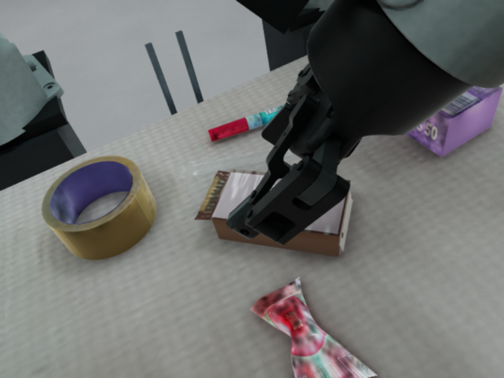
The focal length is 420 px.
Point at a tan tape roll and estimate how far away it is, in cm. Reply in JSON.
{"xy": [96, 183], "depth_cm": 42.4}
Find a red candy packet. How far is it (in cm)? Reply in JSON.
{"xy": [317, 361], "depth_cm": 28.2}
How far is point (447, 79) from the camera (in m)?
0.174
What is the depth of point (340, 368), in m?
0.278
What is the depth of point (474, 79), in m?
0.166
